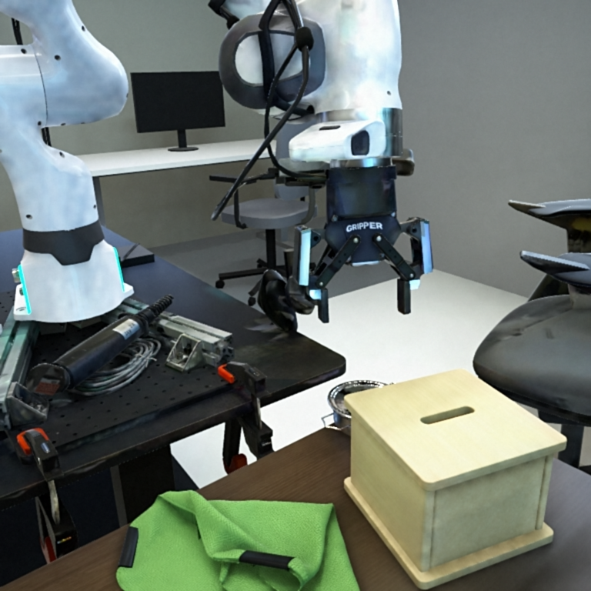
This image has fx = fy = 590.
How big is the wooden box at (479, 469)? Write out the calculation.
Actual span ≈ 20.8 cm
Edges: (352, 500), (562, 450)
Apparent span = √((562 - 352)² + (500 - 450)²) = 216 px
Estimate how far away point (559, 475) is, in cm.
63.7
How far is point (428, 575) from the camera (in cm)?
50.3
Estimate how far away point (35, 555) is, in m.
1.131
